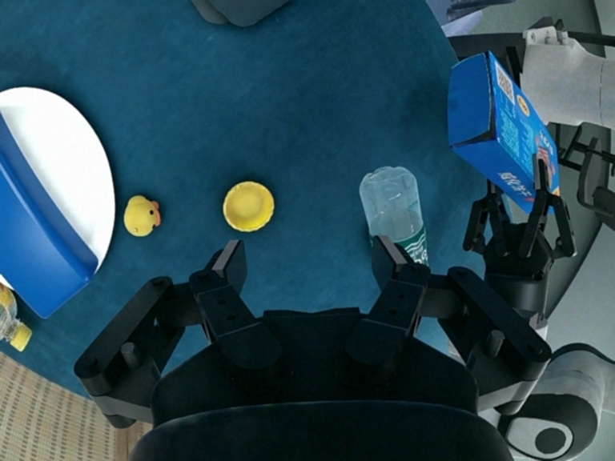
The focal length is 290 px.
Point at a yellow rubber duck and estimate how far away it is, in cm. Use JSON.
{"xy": [138, 214], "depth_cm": 21.2}
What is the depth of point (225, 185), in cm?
25.9
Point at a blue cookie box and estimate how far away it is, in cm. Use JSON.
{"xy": [475, 106], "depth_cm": 19.9}
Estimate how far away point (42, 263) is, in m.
0.164
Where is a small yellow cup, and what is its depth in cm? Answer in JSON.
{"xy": [253, 198], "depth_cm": 27.0}
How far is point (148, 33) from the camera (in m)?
0.176
